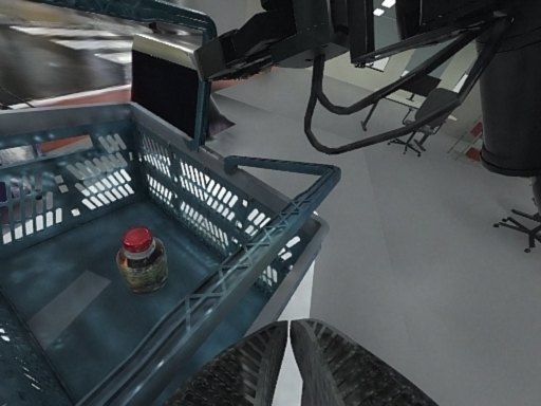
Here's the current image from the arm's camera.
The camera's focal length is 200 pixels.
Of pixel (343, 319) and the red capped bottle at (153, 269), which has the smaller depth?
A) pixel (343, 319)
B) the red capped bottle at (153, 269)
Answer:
B
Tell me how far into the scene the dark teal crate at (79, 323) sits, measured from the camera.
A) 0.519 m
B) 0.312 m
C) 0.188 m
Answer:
B
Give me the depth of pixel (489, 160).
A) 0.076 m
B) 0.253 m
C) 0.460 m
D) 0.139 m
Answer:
B
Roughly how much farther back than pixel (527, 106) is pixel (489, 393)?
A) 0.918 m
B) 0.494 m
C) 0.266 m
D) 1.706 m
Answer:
A
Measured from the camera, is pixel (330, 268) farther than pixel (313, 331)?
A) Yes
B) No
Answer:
A
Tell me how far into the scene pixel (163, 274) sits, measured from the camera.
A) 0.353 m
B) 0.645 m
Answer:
A
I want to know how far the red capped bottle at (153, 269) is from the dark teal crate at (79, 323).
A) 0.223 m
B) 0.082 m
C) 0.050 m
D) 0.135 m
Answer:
D
